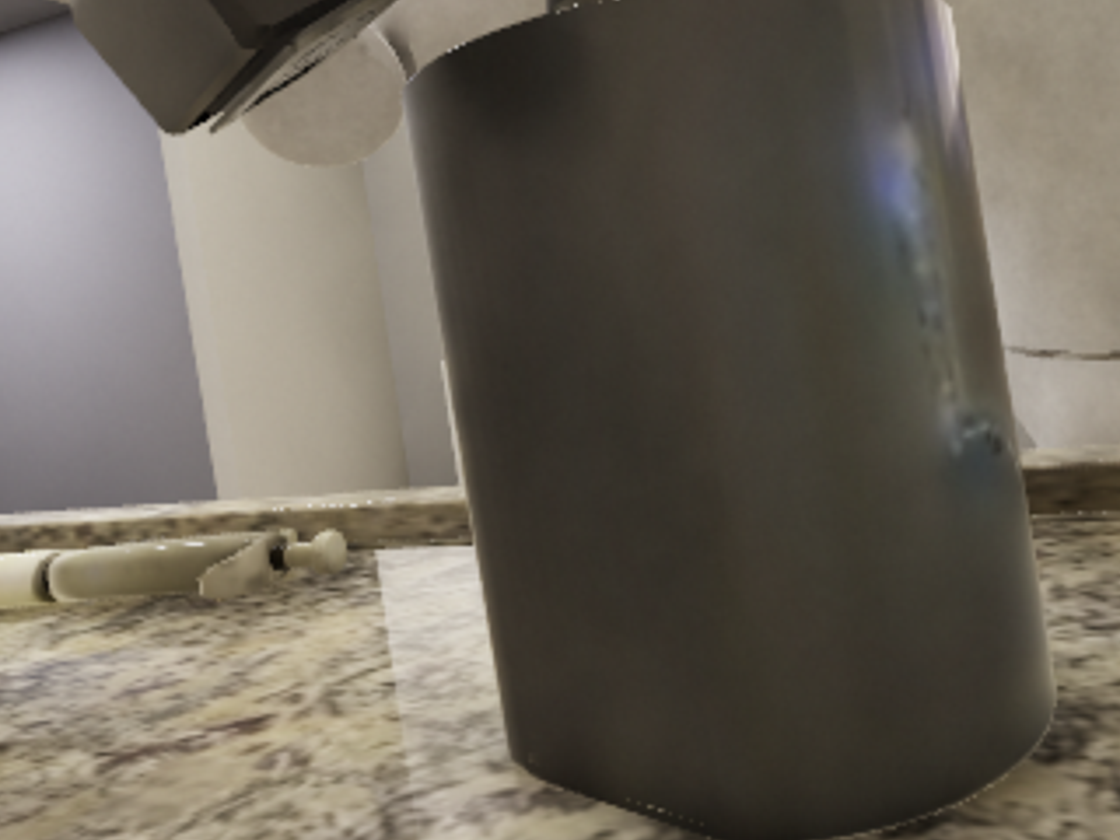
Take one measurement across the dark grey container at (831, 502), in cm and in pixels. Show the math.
Physical span ~ 12.0 cm
Edges: (459, 459), (1007, 374)
Span in pixels = sqrt((1007 - 459)**2 + (459 - 374)**2) = 555 px
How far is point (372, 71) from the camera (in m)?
0.535
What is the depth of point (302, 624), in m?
0.338
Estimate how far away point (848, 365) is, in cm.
16.4
